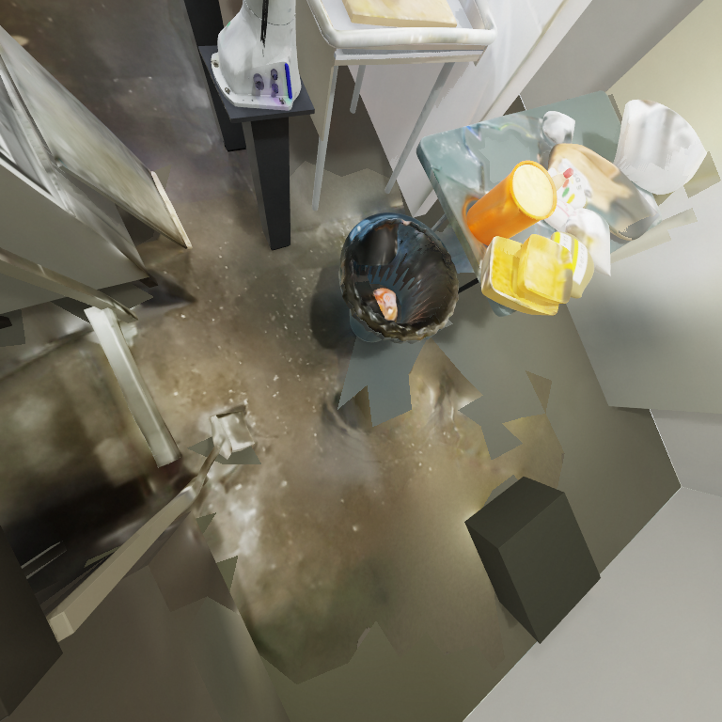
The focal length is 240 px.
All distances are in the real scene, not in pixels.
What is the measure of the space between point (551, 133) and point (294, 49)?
3.541 feet

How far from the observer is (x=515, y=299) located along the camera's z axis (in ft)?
2.78

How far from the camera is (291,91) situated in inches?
25.88

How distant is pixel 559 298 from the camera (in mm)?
883

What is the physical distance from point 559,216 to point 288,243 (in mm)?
1276

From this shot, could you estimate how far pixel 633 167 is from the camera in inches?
44.31

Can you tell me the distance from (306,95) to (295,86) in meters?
0.04

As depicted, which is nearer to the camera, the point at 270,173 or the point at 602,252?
the point at 270,173

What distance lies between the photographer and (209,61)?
0.63 meters

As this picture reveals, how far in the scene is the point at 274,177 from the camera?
91.1 cm

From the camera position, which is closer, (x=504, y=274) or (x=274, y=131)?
(x=274, y=131)

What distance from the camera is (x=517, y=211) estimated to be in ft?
2.44

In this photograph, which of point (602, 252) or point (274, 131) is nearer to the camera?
point (274, 131)

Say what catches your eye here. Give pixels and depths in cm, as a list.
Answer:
- black bin (376,240): 98.5 cm
- brown sack (603,180): 103.6 cm
- white sack (667,144): 100.2 cm
- crumpled white bag (556,124): 102.9 cm

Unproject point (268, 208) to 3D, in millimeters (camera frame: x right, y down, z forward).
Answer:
(-399, -658, 1050)

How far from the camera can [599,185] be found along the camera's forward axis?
1028 millimetres

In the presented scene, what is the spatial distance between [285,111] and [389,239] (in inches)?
19.95

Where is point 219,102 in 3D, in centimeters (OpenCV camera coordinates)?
(-65.6, -120.2, 113.1)
